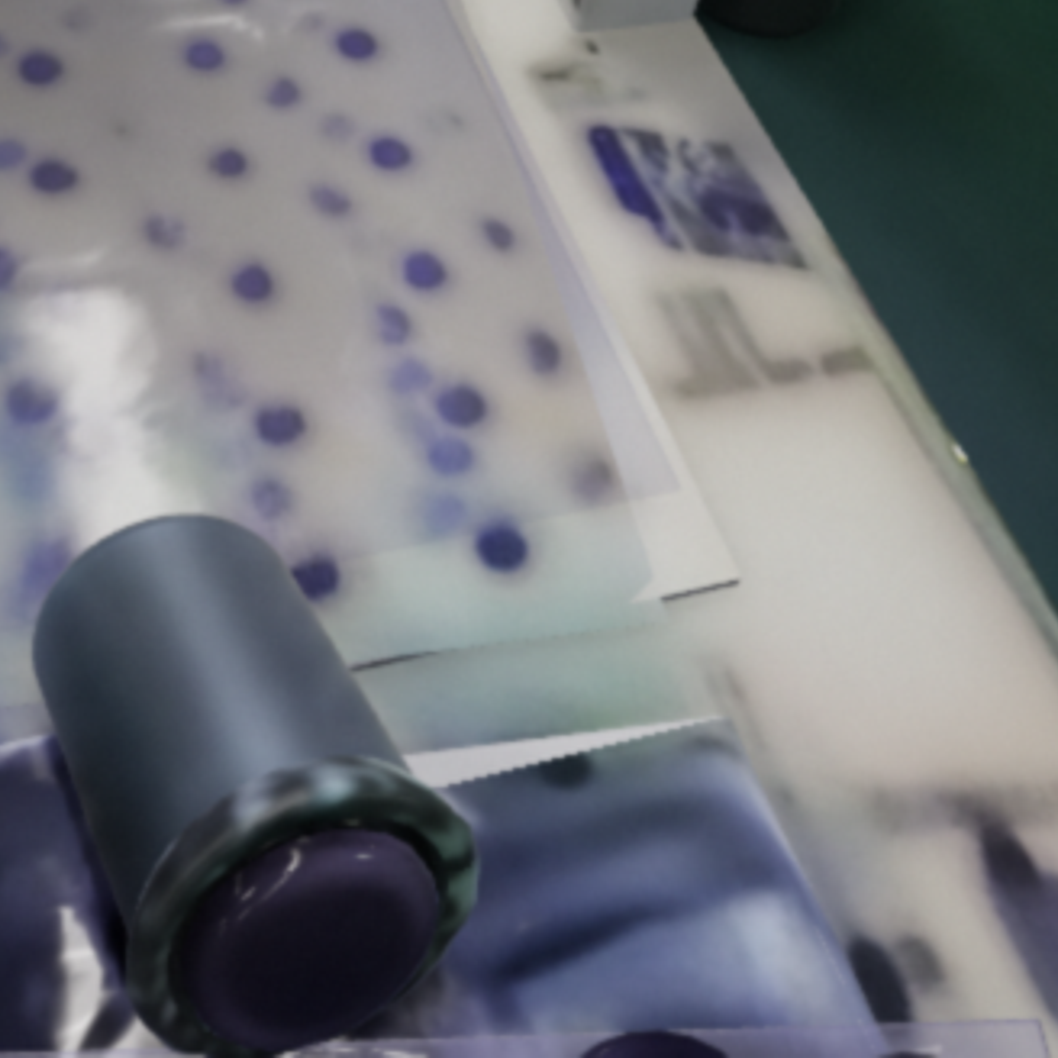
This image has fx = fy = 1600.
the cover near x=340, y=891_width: 46 mm
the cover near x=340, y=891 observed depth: 275 mm
